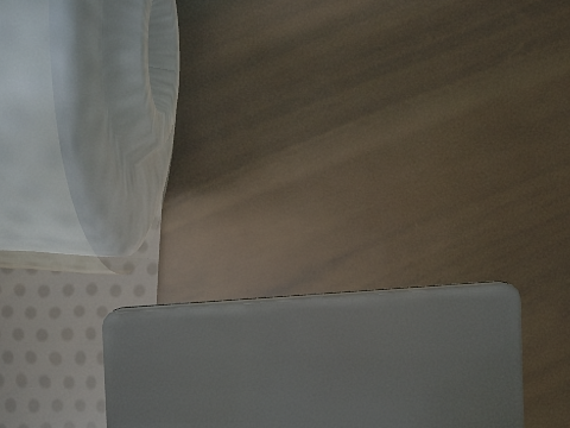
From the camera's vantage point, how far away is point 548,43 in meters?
0.235

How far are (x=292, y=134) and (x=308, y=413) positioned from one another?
0.549 feet

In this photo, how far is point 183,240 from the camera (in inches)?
9.31

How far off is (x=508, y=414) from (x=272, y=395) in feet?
0.100

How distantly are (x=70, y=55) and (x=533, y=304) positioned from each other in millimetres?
186

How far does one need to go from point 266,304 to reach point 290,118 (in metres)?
0.165

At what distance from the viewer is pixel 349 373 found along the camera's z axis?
79 mm

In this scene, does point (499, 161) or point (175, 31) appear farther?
point (499, 161)

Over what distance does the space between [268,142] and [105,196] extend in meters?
0.097

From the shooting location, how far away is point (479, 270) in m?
0.233

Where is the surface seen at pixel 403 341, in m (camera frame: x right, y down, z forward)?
(0.015, 0.016, 0.079)

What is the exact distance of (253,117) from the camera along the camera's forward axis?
237mm

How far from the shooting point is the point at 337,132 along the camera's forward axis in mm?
236

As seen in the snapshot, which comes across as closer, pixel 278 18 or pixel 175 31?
pixel 175 31

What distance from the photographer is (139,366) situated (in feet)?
0.262

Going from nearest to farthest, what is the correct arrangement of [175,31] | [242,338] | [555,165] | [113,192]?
1. [242,338]
2. [113,192]
3. [175,31]
4. [555,165]

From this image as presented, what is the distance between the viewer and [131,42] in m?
0.154

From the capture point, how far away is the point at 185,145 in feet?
0.780

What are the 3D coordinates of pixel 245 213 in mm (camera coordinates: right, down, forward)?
(-15, 0, 236)

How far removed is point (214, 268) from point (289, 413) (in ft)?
0.522

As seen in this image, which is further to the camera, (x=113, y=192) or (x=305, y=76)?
(x=305, y=76)

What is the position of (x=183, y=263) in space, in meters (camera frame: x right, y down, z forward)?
(-0.039, 0.019, 0.236)

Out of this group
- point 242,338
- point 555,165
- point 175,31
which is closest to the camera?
point 242,338
